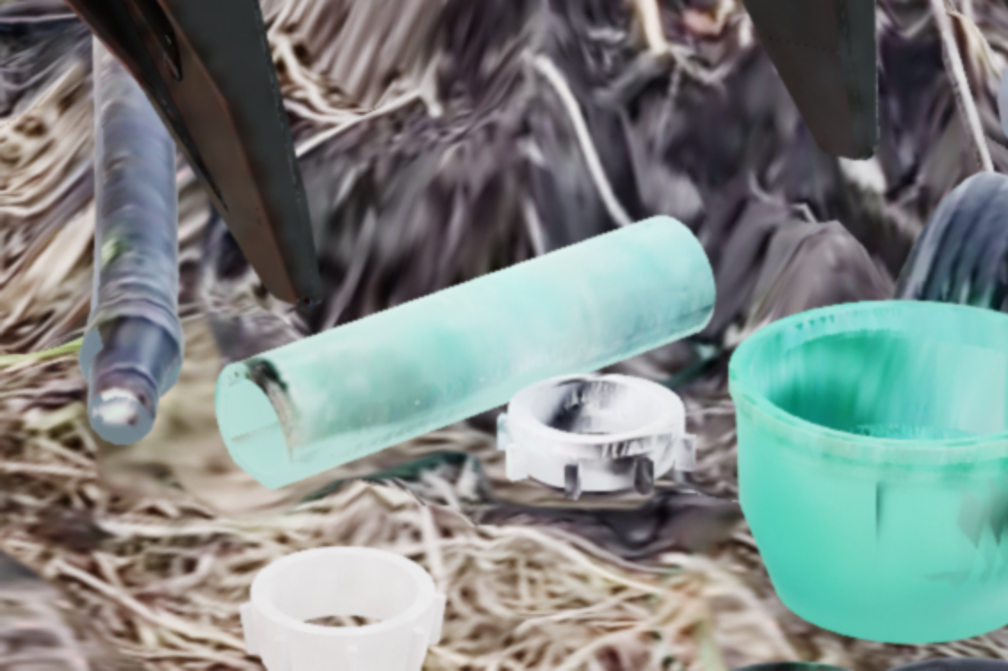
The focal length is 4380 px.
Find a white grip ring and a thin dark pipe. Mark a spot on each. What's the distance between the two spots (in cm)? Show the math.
White grip ring: at (554, 401), depth ≈ 88.7 cm
Thin dark pipe: at (123, 403), depth ≈ 85.6 cm
Gap across the image ≈ 8.4 cm
Depth gap = 88.7 − 85.6 = 3.1 cm
Total distance = √(gap across the image² + depth gap²) = √(8.4² + 3.1²) = 9.0 cm
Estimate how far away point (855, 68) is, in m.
0.58
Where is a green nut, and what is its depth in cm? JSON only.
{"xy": [971, 485], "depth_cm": 79.5}
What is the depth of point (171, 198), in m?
0.93
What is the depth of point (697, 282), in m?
0.91
